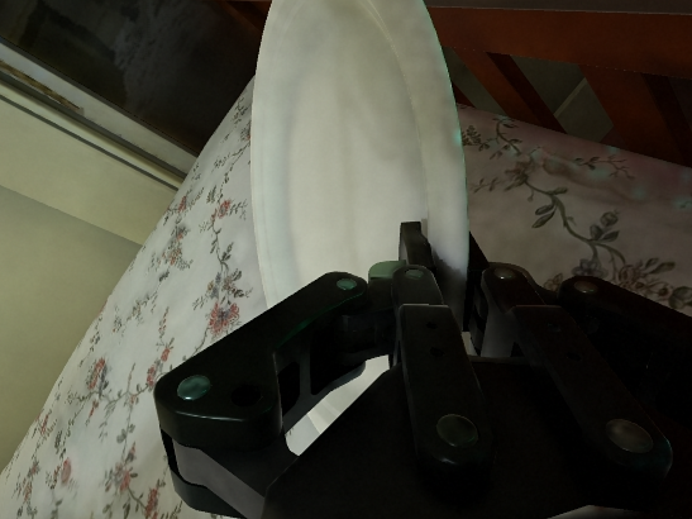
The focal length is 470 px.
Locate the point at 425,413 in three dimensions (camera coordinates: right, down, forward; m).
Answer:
(0.012, 0.024, 0.075)

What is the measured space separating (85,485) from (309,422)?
338mm

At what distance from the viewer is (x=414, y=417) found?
76mm

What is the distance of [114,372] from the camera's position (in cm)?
53.9

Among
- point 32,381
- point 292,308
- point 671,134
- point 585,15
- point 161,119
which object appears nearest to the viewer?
point 292,308

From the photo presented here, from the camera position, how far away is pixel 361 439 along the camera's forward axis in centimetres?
7.8

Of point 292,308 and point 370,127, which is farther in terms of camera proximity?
point 370,127

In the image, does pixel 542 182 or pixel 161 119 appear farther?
pixel 161 119

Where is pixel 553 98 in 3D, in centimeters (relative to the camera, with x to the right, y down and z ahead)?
(44.1, -34.3, 101.8)

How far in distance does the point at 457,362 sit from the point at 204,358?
0.05 meters

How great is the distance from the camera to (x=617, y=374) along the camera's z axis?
121 millimetres

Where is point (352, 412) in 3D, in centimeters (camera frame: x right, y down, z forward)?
(0.1, 2.7, 8.4)

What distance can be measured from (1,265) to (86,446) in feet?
1.26

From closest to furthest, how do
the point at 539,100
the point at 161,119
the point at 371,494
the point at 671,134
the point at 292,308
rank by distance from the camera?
the point at 371,494
the point at 292,308
the point at 671,134
the point at 539,100
the point at 161,119

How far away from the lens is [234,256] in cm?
44.0

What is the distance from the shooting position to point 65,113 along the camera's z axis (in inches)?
26.14

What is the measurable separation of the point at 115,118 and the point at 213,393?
76.4 centimetres

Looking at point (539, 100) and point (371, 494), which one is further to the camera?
point (539, 100)

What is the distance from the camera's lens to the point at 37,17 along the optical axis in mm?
635

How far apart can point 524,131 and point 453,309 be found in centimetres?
19.7

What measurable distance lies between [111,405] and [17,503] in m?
0.25

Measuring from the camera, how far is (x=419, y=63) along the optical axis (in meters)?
0.14

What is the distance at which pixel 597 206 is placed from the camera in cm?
23.6
